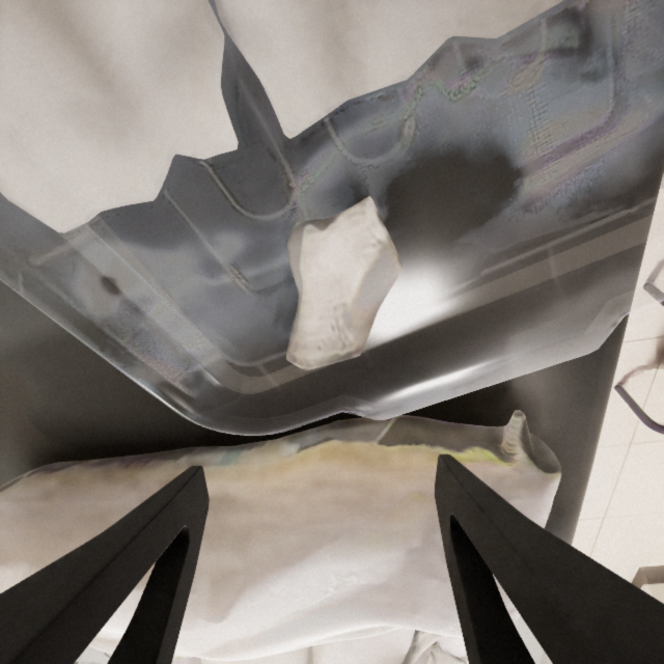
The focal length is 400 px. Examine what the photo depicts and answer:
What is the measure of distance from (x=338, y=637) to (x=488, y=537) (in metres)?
0.215

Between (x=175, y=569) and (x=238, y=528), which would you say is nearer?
(x=175, y=569)

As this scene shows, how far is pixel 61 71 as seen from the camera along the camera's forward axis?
118 mm

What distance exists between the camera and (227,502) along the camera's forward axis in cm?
19.2

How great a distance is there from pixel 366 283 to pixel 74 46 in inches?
4.55

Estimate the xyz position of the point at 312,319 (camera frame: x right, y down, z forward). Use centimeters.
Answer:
(-0.8, -0.5, 16.7)

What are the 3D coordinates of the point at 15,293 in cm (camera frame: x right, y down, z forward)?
(-15.7, -1.9, 20.0)

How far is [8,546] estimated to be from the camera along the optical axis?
0.675ft

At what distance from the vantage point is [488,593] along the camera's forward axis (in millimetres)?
86

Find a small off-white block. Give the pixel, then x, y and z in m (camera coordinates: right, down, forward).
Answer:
(340,277), at (0.003, -0.021, 0.156)

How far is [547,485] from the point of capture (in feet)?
0.465

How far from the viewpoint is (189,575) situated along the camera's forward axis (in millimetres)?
98

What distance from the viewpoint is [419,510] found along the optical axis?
0.507 feet

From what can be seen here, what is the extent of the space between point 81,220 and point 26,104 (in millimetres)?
39

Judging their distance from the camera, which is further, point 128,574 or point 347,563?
point 347,563

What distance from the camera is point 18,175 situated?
0.138 m

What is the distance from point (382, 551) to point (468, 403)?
0.111 meters

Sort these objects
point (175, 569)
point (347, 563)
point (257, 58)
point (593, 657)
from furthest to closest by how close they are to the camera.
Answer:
point (347, 563) → point (257, 58) → point (175, 569) → point (593, 657)
